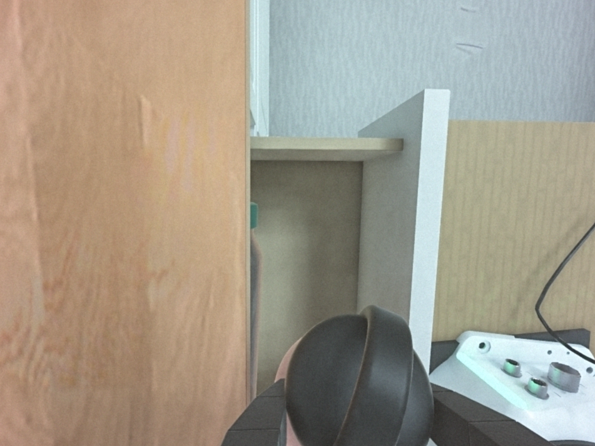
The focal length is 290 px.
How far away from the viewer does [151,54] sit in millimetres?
130

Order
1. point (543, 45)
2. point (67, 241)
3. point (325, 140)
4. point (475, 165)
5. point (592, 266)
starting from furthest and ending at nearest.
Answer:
point (543, 45) → point (592, 266) → point (475, 165) → point (325, 140) → point (67, 241)

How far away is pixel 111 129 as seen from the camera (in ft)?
0.44

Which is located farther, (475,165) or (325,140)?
(475,165)

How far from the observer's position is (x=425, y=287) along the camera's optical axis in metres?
0.20

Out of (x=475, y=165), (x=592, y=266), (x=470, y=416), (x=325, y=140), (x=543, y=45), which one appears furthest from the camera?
(x=543, y=45)

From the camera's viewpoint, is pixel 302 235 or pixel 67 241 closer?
pixel 67 241

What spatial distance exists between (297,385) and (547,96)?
124.0cm

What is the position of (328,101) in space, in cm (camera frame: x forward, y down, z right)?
(87.1, -37.4, 9.6)

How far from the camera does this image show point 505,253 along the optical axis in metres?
0.32

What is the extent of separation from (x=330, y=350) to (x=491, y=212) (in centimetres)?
29.2

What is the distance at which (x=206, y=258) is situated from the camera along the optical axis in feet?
0.48

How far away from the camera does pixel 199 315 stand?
5.87 inches

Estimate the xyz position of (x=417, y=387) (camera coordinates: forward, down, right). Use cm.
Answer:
(10.3, 5.8, 4.2)

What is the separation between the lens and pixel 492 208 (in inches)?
12.31

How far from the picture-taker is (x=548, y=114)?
0.93 meters

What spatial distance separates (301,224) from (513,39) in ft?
3.48

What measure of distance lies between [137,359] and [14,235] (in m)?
0.09

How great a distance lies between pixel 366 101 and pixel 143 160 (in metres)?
0.87

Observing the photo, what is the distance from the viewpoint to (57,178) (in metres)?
0.14

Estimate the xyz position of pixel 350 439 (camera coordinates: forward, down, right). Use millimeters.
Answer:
(74, 55, 13)

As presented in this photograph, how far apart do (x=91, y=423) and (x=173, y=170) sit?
0.14 metres

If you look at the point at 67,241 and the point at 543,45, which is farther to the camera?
the point at 543,45
